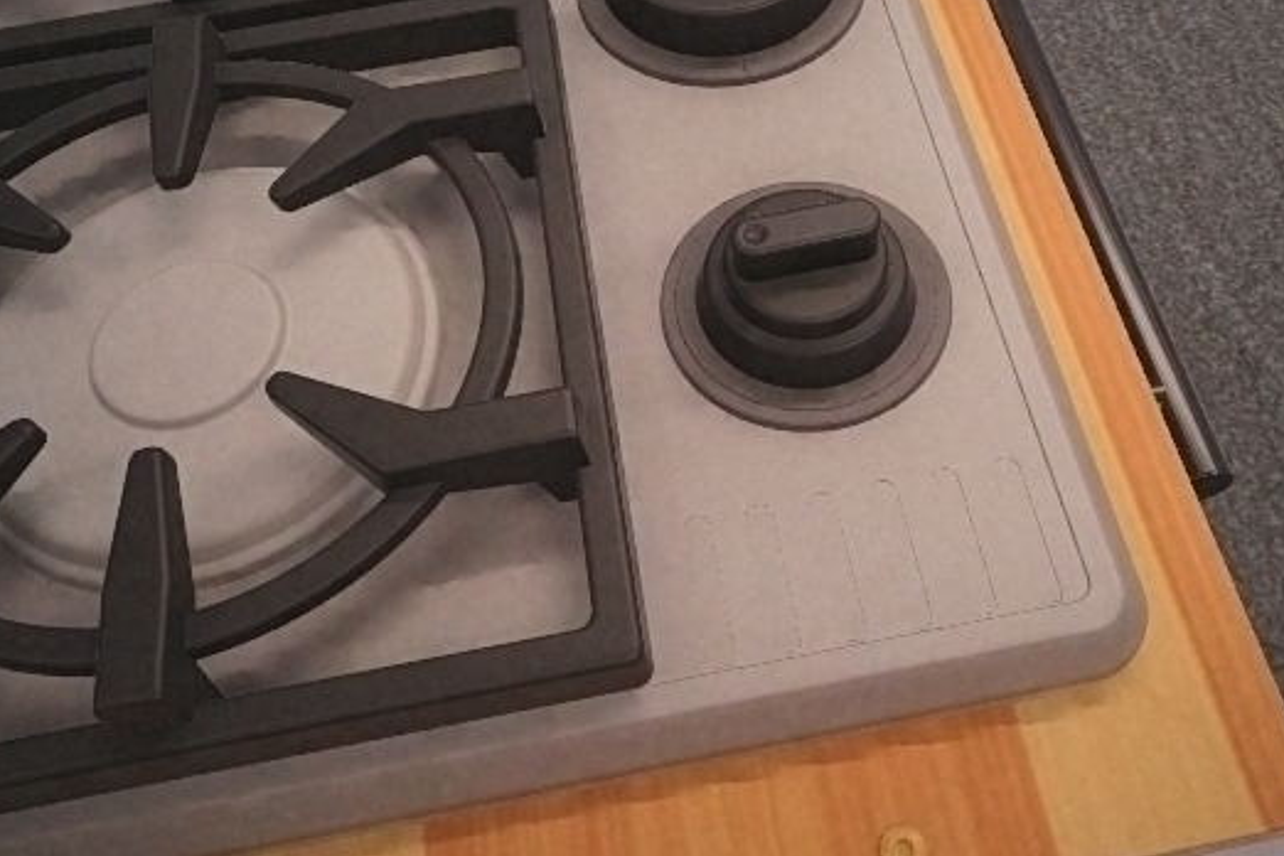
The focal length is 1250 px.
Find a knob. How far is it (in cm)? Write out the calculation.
Location: (778, 284)
Opposite edges: (696, 289), (917, 289)
Size in pixels = 917 - 696 = 221 px
True size ≈ 3.5 cm
Depth = focal length · true size / size in pixels = 1250 · 3.5 / 221 = 19.8 cm
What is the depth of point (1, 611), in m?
0.19
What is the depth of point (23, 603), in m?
0.19
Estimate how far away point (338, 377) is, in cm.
19.9
